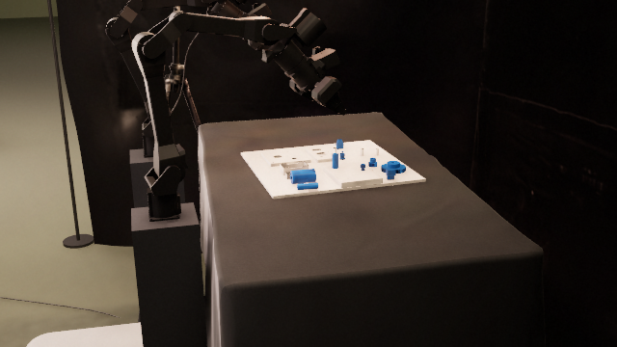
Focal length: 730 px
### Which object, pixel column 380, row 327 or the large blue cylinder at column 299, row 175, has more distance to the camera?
large blue cylinder at column 299, row 175

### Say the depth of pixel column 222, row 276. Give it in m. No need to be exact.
1.3

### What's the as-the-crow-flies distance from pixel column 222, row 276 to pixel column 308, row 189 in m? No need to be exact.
0.5

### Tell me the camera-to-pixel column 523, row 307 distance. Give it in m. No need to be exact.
1.4

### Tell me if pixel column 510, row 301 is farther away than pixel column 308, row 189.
nope

